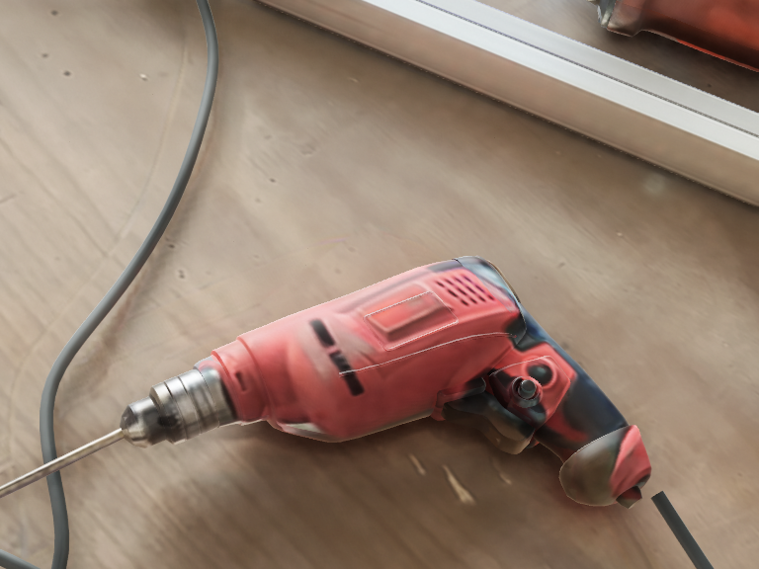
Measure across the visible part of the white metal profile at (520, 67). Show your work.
Real size ≈ 4.6 cm
Edge pixels: (506, 104), (530, 45)
Size in pixels = sqrt((530 - 506)^2 + (104 - 45)^2) = 64 px
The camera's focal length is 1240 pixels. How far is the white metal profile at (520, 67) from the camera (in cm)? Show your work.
Depth = focal length * real size / size in pixels = 1240 * 4.6 / 64 = 89.1 cm
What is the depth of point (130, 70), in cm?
85.8
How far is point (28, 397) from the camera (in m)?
0.721
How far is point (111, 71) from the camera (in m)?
0.856
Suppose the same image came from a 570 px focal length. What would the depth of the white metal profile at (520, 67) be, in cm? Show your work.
Depth = focal length * real size / size in pixels = 570 * 4.6 / 64 = 41.0 cm
